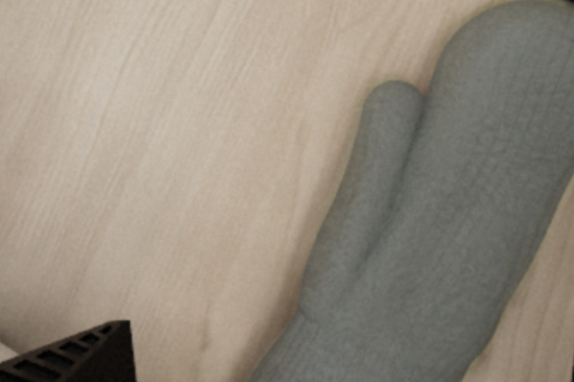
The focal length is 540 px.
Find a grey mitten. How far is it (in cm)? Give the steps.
Position in the image: (415, 297)
Edge pixels: (329, 192), (524, 290)
Size in the image = √((524 - 329)² + (290 - 192)²) = 218 px
True size ≈ 8.8 cm
Depth = focal length · true size / size in the image = 540 · 8.8 / 218 = 21.8 cm
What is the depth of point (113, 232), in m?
0.224
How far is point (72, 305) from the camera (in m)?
0.222
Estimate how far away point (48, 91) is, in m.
0.221
